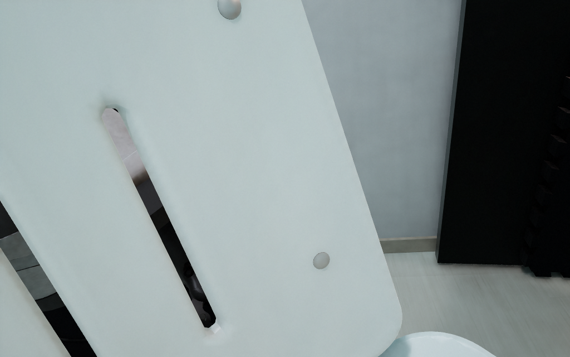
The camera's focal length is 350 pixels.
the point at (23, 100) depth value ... 13.3 centimetres.
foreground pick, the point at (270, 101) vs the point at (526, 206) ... The point at (270, 101).
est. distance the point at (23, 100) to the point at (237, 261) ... 12.1 centimetres.
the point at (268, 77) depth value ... 17.9 centimetres.
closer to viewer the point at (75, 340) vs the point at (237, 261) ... The point at (237, 261).
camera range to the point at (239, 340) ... 20.6 centimetres.
